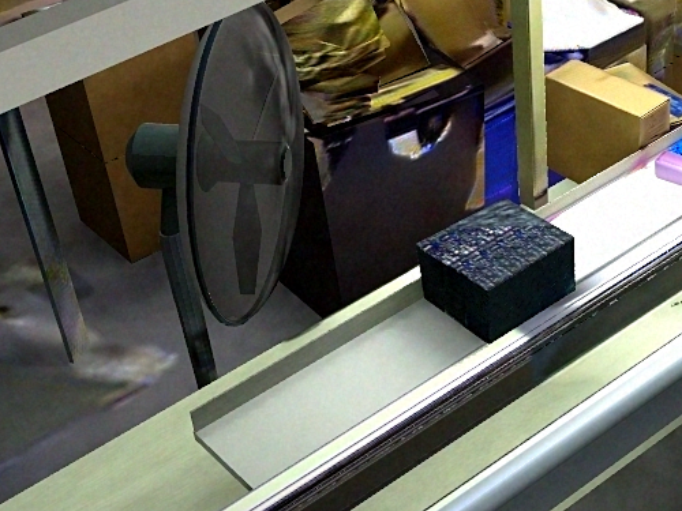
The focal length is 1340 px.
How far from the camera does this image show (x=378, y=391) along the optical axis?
2.403 m

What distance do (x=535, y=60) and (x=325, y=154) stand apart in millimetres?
748

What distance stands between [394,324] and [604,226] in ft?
1.650

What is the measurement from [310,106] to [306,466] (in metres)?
1.261

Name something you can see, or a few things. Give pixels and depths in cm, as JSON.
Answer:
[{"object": "pedestal fan", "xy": [247, 172], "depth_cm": 255.7}]

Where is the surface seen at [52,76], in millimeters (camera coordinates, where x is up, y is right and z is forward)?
(205, -330, 1558)

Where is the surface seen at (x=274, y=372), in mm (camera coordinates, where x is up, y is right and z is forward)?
(-212, -119, 2430)

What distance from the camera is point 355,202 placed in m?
3.496

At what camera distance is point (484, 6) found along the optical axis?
13.046ft

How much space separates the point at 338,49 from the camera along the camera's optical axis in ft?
10.802

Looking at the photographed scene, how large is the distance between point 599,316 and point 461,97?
108.8 centimetres

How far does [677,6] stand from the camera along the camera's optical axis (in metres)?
4.156

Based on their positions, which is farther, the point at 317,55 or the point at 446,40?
the point at 446,40

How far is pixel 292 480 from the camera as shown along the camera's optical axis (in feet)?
7.391

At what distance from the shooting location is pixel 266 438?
234.3cm

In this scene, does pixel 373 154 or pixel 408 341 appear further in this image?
pixel 373 154

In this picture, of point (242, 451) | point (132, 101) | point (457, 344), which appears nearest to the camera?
point (242, 451)

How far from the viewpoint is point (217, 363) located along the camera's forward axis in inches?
147.43
